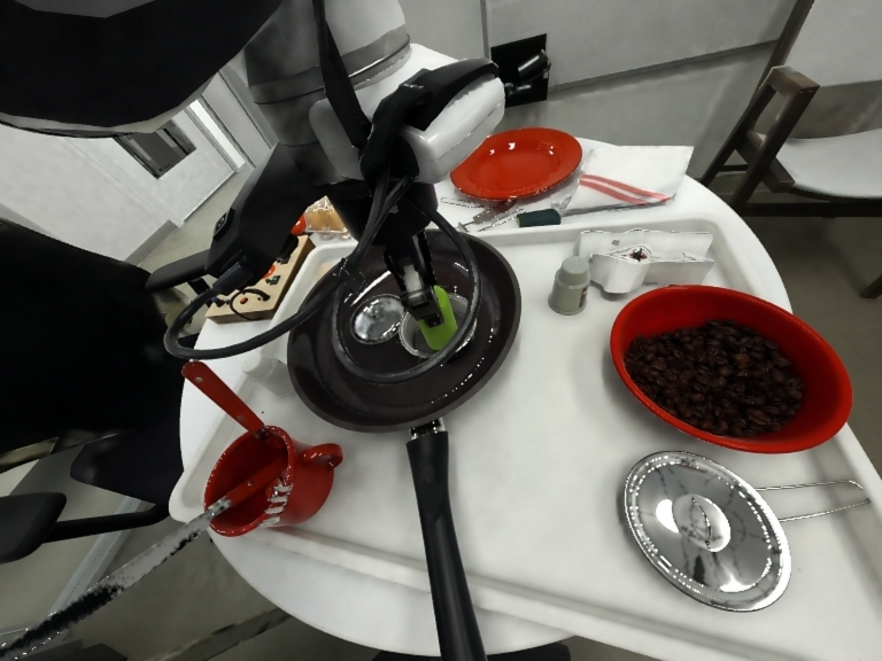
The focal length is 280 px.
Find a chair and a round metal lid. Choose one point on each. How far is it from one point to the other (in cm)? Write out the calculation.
Chair: at (820, 32), depth ≈ 82.9 cm
Round metal lid: at (727, 529), depth ≈ 20.3 cm
Offset in the image plane ≈ 139.4 cm
Depth offset = 82.9 - 20.3 = 62.6 cm
Straight-line distance = √(offset in the image plane² + depth offset²) = √(139.4² + 62.6²) = 152.8 cm
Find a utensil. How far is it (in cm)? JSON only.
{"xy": [123, 581], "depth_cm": 19.4}
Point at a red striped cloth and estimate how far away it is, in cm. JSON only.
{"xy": [609, 185], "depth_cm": 43.3}
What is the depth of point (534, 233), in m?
0.427
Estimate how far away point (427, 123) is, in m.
0.116
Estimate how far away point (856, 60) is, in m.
0.840
